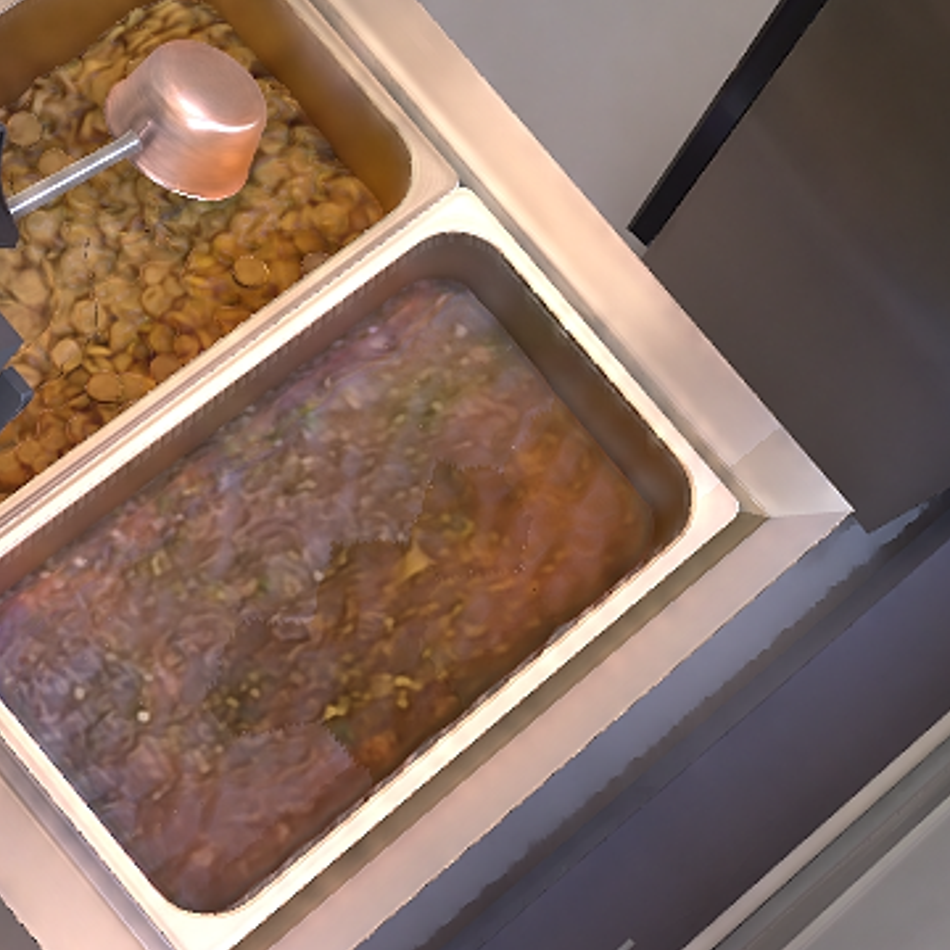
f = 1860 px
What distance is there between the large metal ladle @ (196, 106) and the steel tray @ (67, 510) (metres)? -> 0.33 m
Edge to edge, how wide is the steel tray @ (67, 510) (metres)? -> 0.33 m
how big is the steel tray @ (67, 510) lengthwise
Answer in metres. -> 0.53 m
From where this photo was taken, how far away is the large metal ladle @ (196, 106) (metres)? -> 1.41 m
